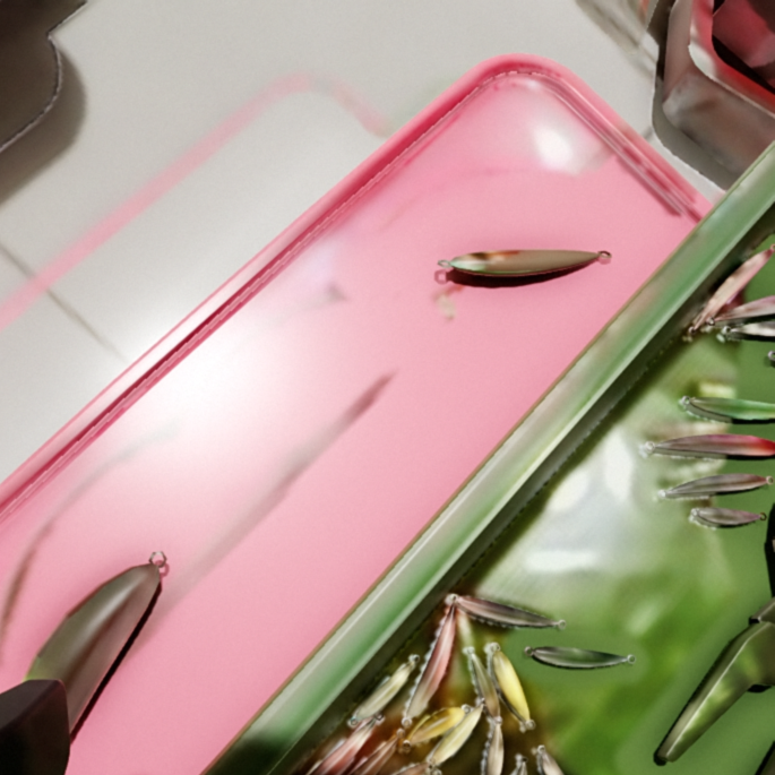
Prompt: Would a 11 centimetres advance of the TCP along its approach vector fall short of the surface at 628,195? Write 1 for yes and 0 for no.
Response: 1

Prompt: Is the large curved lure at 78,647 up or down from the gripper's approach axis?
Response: In gripper coordinates, the vertical direction toward the large curved lure at 78,647 is down.

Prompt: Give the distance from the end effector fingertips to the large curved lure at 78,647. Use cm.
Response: The gap from the gripper tips to the large curved lure at 78,647 is around 10.2 centimetres.

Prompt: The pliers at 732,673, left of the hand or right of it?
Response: To center on the pliers at 732,673, the arm must translate right.

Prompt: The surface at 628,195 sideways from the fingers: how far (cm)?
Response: The sideways correction needed to align the end effector with the surface at 628,195 is 6.6 centimetres to the right.

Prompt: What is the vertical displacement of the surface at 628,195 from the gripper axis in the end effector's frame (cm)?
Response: In the tool frame, the up-or-down offset from the tool line to the surface at 628,195 is 6.7 centimetres up.

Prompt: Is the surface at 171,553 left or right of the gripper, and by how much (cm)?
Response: Lining my fingers up with the surface at 171,553 takes a sideways move of 4.8 centimetres to the left.

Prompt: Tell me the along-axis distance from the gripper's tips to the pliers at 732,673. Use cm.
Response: For the fingertips to be even with the pliers at 732,673, the arm must advance 8.8 centimetres.

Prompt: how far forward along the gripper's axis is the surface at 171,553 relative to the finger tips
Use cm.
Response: The remaining forward travel before the fingers are even with the surface at 171,553 is 9.5 centimetres.

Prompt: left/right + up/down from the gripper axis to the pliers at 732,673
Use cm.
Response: The alignment correction needed for the pliers at 732,673 in the gripper frame is 7.9 centimetres to the right and 4.0 centimetres down.

